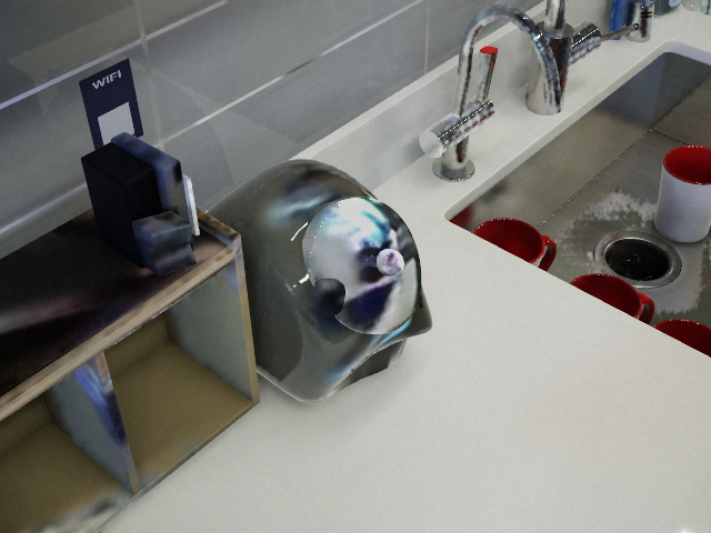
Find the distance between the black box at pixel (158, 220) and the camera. Approx. 69.6 centimeters.
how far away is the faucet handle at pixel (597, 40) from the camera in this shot Approx. 124.7 centimeters.
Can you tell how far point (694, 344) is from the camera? Approx. 104.9 centimeters.
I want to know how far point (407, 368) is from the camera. Approx. 91.3 centimeters.
